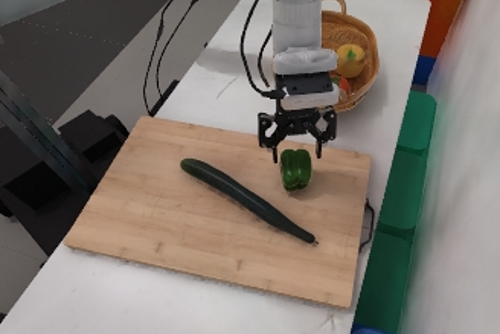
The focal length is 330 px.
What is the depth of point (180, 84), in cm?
90.3
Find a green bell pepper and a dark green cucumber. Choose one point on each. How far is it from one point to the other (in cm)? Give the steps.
Green bell pepper: pixel (294, 160), depth ≈ 67.1 cm
Dark green cucumber: pixel (212, 180), depth ≈ 67.8 cm
Offset in the image plane ≈ 17.2 cm
Depth offset = 67.8 - 67.1 = 0.7 cm
Distance = √(offset in the image plane² + depth offset²) = √(17.2² + 0.7²) = 17.2 cm
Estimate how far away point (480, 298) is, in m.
0.448
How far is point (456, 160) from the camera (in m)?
0.758
